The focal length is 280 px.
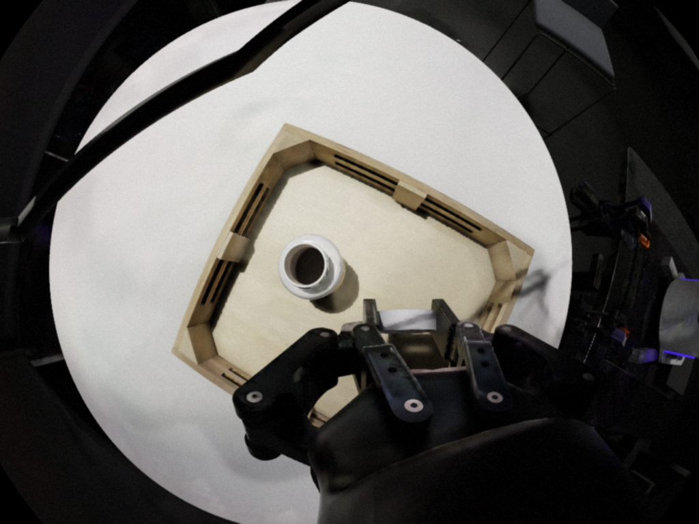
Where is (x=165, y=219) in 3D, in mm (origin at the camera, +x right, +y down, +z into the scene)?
(-247, -57, 314)

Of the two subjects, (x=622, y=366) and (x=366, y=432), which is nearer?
(x=366, y=432)

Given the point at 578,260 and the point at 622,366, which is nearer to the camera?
the point at 622,366

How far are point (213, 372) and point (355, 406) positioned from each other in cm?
24.0

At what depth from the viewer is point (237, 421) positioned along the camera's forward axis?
11.53 inches

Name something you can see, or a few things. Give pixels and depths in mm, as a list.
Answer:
- seat [553,21]: 569 mm
- white cap [418,316]: 145 mm
- bottle [308,263]: 299 mm

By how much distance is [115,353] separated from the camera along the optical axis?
30.2 centimetres

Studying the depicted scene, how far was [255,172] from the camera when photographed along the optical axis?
261 millimetres

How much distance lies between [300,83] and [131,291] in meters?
0.375

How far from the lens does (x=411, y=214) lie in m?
0.303

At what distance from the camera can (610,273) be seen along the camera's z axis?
333 mm

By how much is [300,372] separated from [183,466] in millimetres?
410

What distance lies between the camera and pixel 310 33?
1.087 feet

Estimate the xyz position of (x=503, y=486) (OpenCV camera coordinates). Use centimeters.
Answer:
(2.1, 3.1, 2.5)

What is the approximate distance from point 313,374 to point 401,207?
23.7cm

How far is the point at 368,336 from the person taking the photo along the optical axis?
11.7 cm

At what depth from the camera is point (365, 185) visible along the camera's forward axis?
30.7 centimetres
